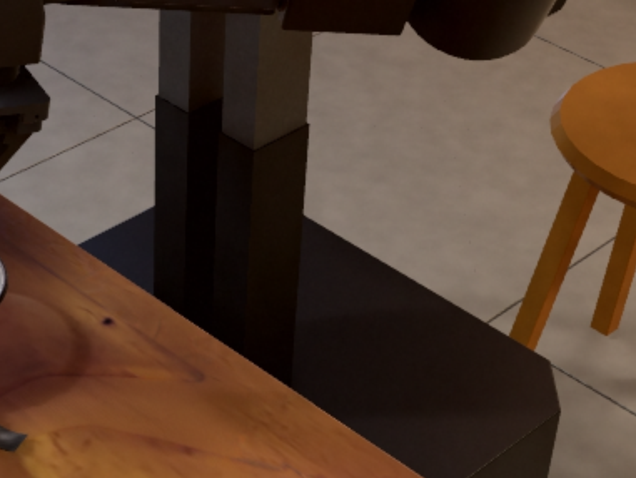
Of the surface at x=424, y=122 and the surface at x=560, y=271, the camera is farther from the surface at x=424, y=122.
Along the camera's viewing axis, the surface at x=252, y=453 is 1.08 m out.
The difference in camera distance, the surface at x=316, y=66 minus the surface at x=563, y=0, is 1.93 m.
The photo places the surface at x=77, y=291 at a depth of 1.21 m.
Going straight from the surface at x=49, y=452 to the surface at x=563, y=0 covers 0.44 m.
